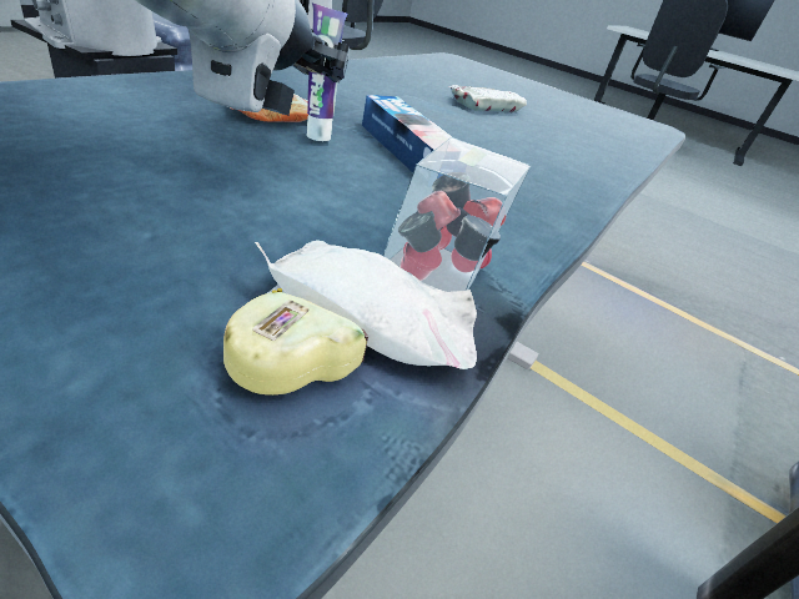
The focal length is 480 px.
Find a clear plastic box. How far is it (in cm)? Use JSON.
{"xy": [426, 237], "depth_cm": 39.5}
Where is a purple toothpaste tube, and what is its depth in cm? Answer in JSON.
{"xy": [325, 92], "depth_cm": 61.4}
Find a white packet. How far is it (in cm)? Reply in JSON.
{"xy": [376, 297], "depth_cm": 34.6}
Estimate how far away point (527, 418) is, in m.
1.340
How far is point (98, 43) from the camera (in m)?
0.770
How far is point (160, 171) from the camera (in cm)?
50.7
